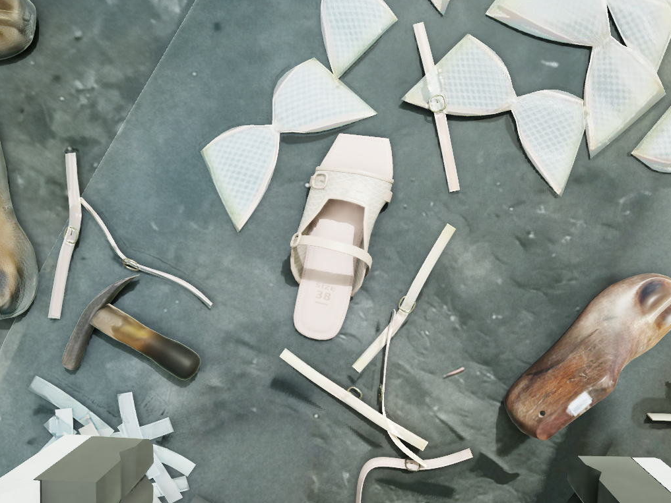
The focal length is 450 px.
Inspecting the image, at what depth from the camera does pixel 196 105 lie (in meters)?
0.544

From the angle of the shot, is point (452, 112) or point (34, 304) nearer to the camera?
point (452, 112)

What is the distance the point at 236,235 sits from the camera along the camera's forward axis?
55.0cm

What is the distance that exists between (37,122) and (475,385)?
61.8cm

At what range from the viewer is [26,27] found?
0.534 metres

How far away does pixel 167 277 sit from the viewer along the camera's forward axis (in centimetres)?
55.3

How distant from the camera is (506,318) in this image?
1.747ft

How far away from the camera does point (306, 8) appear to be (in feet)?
1.730

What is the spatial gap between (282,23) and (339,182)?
0.667 ft

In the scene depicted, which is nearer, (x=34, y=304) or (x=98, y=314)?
(x=98, y=314)

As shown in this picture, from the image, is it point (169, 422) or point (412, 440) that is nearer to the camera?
point (412, 440)

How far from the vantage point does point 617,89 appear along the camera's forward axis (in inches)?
19.74

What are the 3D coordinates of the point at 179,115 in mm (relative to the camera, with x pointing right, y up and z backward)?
(-183, 161, -546)

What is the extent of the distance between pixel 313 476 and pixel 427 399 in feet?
0.564

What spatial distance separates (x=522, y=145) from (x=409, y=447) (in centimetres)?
39.2

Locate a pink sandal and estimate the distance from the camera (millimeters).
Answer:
(336,207), 532 millimeters

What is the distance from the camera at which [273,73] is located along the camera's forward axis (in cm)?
53.5

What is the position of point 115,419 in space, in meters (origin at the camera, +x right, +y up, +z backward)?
(-0.271, -0.208, -0.575)
